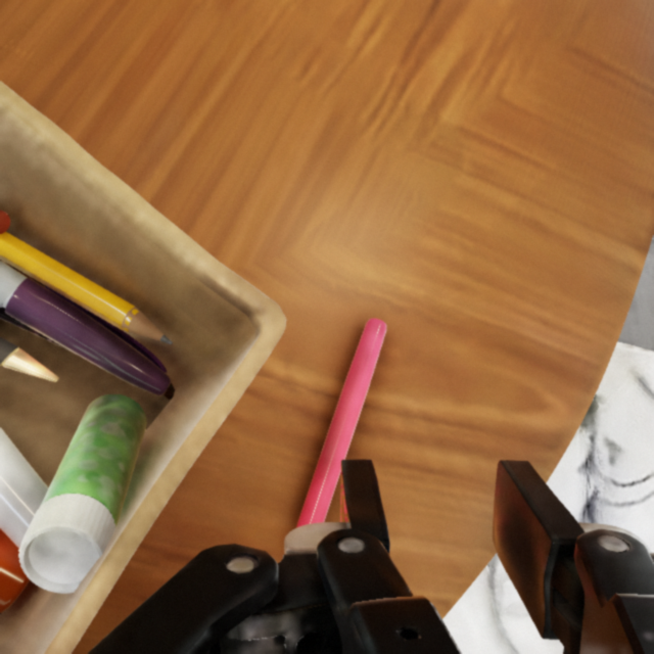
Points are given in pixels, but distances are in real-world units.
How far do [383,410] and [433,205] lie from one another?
0.100m

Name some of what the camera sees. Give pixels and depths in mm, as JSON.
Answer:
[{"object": "green cylinder", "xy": [65, 523], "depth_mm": 154}, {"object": "pink marker", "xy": [363, 359], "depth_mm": 284}]

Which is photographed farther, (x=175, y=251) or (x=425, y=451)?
(x=425, y=451)

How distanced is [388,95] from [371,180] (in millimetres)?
47

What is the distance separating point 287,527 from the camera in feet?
0.867

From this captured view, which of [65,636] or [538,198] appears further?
[538,198]

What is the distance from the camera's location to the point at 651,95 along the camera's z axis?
1.341 ft

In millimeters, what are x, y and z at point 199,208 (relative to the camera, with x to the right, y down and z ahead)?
(-50, -47, 284)

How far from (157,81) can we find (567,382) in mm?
223

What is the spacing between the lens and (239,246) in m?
0.287

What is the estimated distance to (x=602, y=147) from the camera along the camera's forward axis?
0.382 metres

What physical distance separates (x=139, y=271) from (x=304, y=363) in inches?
4.34

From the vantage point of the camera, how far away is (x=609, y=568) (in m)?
0.114

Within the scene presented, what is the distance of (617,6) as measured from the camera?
1.372 ft

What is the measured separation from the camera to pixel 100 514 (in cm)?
16.2

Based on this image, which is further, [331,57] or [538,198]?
[538,198]

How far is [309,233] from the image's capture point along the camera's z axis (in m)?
0.300

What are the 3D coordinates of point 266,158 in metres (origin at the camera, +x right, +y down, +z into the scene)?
(-0.026, -0.071, 0.302)
